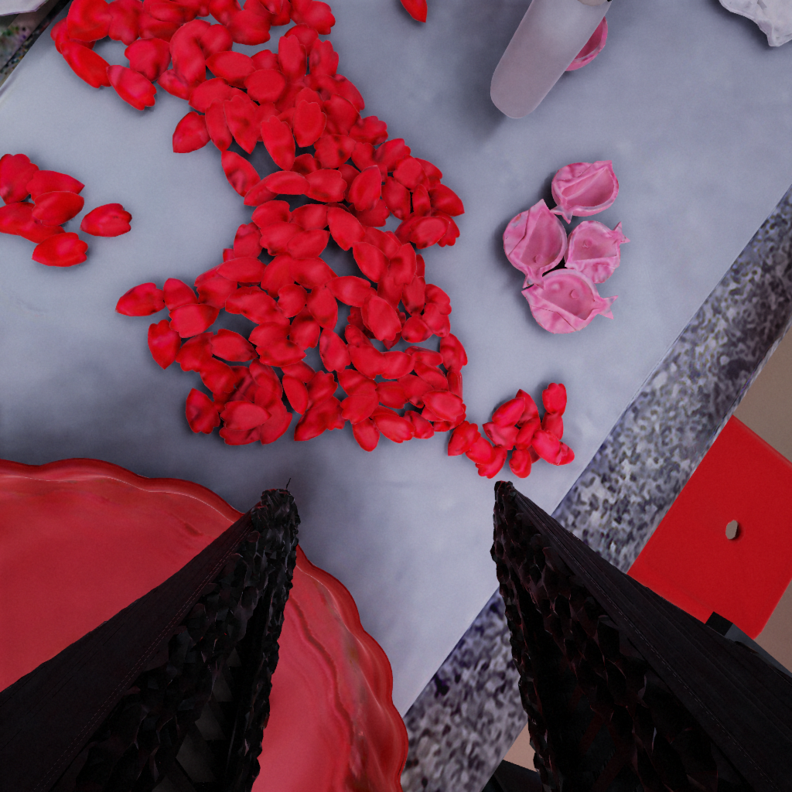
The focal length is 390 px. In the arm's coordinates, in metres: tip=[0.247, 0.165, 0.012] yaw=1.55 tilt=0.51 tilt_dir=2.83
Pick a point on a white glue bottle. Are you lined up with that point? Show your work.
White glue bottle: pixel (543, 29)
Where the gripper would land: (360, 443)
Gap right in the image ≈ 0.060 m
Gap up in the image ≈ 0.148 m
Image right, in the arm's axes = (cos(yaw), sin(yaw)) = (cos(1.55), sin(1.55)) = (0.021, 1.000)
Image up, in the arm's axes = (-sin(yaw), cos(yaw)) = (-1.000, 0.021)
Move = gap right · image right + gap up · image up = 0.060 · (0.021, 1.000) + 0.148 · (-1.000, 0.021) = (-0.147, 0.063) m
Target = tip + move = (0.247, 0.165) + (-0.147, 0.063) = (0.100, 0.228) m
Length of the move = √((-0.147)² + 0.063²) = 0.160 m
Lined up (within 0.02 m)? 0.160 ≥ 0.02, so no
